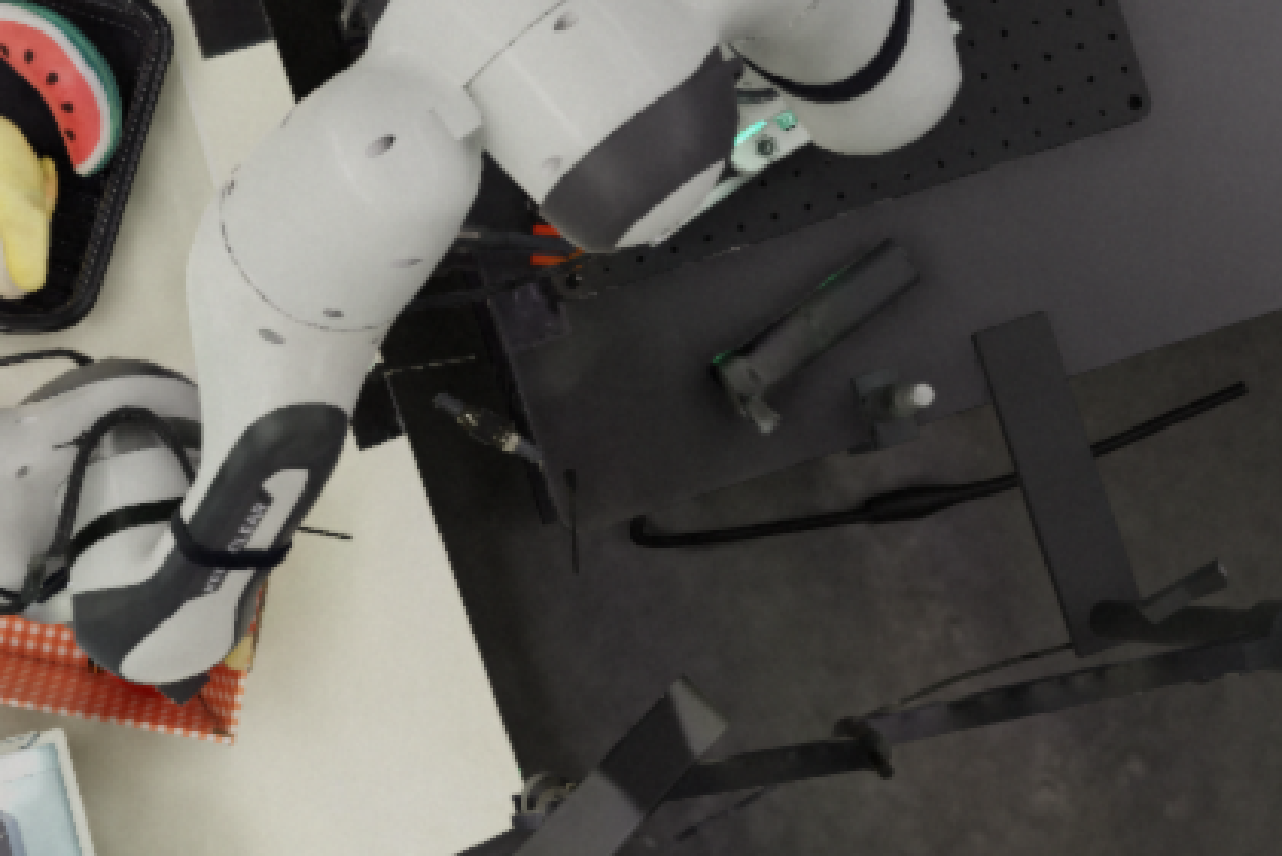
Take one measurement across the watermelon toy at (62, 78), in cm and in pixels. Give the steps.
Actual span ≈ 12.5 cm
Endpoints: (5, 0), (115, 149)
Apparent span = √((115 − 5)² + (149 − 0)²) = 185 px
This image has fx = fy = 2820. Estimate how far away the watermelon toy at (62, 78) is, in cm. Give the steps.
Distance from the camera = focal length × actual span / apparent span = 2820 × 12.5 / 185 = 190.5 cm
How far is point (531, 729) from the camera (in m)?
2.72
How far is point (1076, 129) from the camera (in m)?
2.03
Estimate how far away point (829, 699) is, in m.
2.75
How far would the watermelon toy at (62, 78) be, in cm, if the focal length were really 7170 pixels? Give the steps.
Distance from the camera = focal length × actual span / apparent span = 7170 × 12.5 / 185 = 484.5 cm
